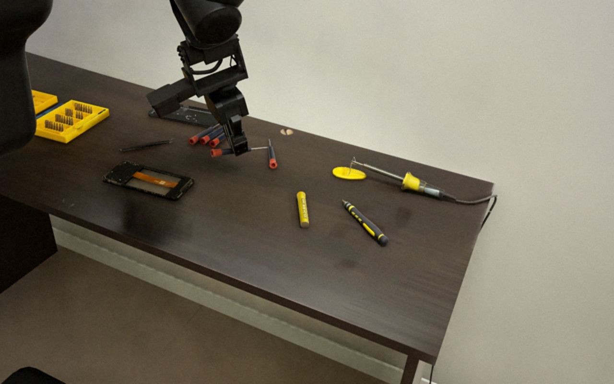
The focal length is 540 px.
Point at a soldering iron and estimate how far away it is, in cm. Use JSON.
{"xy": [419, 185], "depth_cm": 105.0}
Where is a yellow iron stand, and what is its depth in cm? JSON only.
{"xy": [347, 172], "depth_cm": 110.4}
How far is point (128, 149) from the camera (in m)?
1.120
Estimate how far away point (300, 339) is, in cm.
164.7
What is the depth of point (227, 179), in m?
1.059
